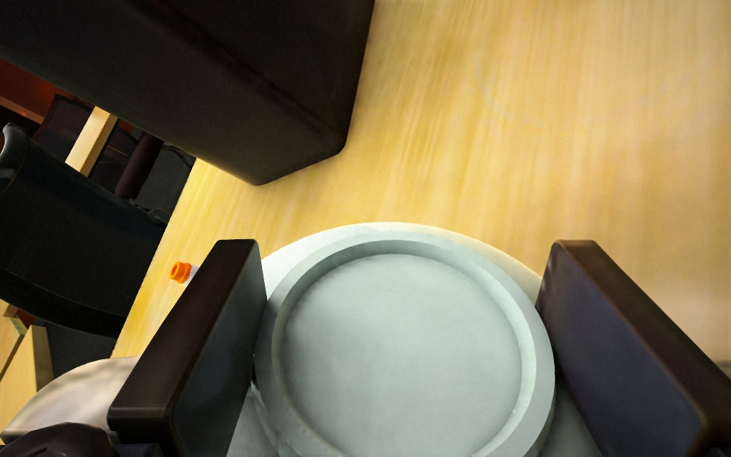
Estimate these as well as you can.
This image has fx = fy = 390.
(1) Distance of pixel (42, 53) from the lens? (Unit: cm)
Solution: 28.9
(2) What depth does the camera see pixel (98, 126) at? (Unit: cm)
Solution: 165.5
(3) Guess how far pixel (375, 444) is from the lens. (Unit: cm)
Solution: 6.3
